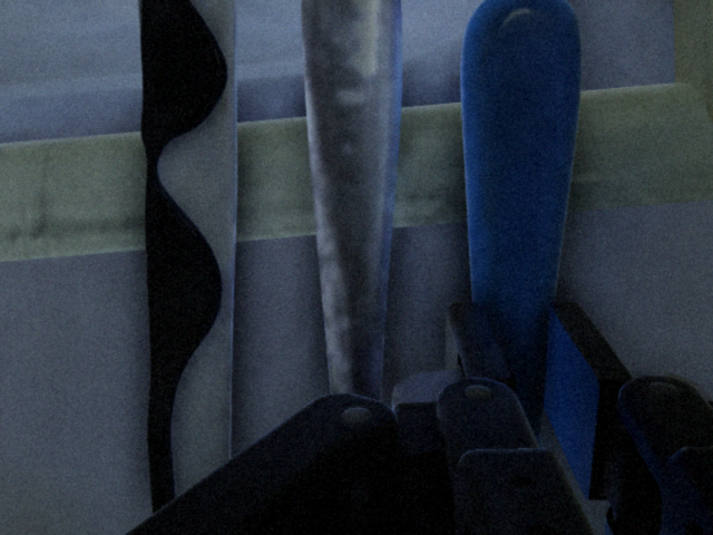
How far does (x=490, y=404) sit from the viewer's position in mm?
120

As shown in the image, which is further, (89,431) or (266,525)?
(89,431)

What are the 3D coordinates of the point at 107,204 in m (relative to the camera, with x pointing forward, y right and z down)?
(0.175, -0.052, -0.013)

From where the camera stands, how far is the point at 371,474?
11.5 cm

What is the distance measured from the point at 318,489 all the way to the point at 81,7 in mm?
293

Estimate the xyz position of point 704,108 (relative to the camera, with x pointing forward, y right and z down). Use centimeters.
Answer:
(17.6, 7.2, -3.3)

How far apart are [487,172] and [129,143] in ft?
0.25

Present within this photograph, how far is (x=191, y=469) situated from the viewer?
0.18 metres

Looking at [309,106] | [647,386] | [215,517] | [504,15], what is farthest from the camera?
[309,106]

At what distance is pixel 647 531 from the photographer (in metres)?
0.13

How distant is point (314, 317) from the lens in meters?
0.18

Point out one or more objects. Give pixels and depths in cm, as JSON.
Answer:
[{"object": "silver fork", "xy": [354, 57], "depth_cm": 17.0}]

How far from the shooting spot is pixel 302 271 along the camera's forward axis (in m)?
0.18

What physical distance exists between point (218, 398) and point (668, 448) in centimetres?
9.4

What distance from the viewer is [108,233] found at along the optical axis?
17.5 cm

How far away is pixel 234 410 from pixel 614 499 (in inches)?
3.32

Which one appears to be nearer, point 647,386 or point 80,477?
point 647,386

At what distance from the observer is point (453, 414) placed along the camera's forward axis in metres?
0.12
